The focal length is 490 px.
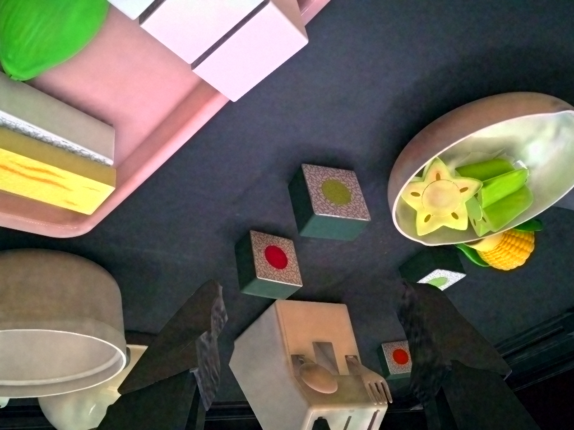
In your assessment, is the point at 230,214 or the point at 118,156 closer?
the point at 118,156

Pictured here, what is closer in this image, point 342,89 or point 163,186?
point 342,89

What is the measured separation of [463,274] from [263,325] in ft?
0.56

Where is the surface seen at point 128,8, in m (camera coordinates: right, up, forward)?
(-0.048, 0.062, 0.145)

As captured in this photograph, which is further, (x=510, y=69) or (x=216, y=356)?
(x=510, y=69)

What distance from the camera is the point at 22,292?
0.27 m

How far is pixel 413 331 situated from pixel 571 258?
0.42 meters

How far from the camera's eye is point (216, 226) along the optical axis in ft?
1.04

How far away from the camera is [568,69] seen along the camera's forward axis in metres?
0.25

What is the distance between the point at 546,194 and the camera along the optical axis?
1.006 ft

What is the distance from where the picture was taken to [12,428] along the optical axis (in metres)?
0.53

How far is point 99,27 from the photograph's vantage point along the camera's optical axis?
7.30 inches

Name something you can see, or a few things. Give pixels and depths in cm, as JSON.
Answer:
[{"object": "yellow block", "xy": [28, 175], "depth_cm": 20.0}, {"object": "dark green block", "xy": [314, 203], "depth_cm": 26.2}]

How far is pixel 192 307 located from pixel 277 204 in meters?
0.20

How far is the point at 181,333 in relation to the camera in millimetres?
107

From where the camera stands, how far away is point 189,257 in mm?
341

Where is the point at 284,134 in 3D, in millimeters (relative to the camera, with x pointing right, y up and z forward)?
(-1, 43, 258)

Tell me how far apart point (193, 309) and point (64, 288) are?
20.4cm
